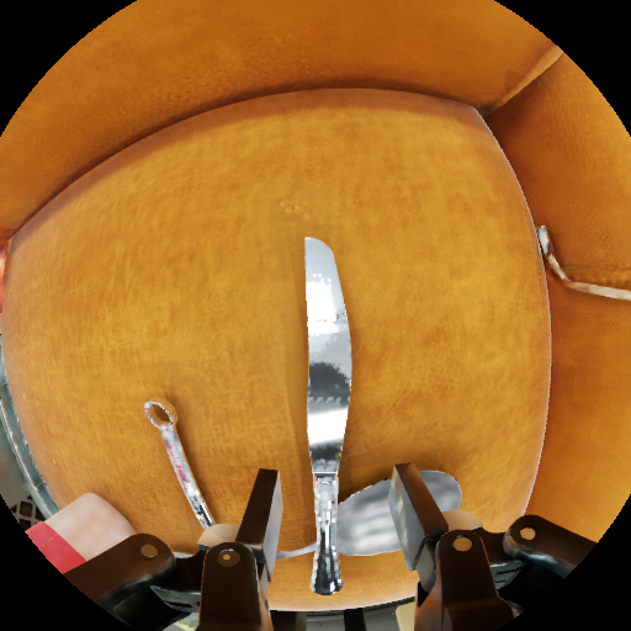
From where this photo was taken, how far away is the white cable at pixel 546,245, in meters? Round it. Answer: 0.11
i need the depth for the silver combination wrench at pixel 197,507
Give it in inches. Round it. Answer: 4
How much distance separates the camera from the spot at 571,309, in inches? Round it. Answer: 4
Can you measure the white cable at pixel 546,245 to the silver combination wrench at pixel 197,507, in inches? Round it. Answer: 11
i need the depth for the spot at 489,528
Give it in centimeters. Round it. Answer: 12
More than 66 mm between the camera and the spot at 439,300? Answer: Yes
